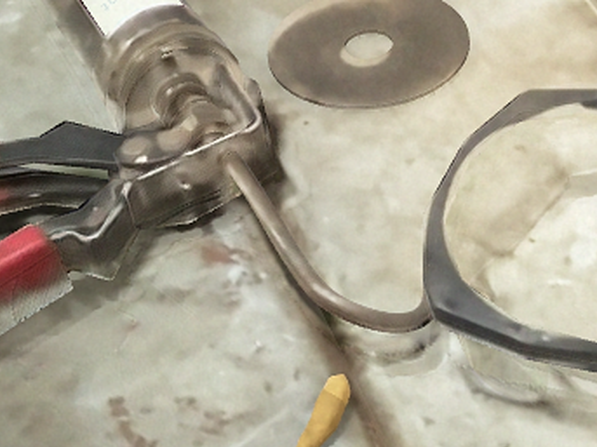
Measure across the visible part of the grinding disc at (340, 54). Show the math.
True span ≈ 9.1 cm
Edges: (266, 54), (467, 54)
Apparent span = 467 - 266 = 201 px
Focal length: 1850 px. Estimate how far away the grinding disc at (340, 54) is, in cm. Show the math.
Distance from the camera = focal length × true span / apparent span = 1850 × 9.1 / 201 = 83.8 cm
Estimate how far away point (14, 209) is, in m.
0.750
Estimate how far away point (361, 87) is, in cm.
81.5
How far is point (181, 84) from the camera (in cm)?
75.6
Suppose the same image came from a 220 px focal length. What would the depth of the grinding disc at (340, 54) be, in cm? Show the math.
Distance from the camera = focal length × true span / apparent span = 220 × 9.1 / 201 = 10.0 cm
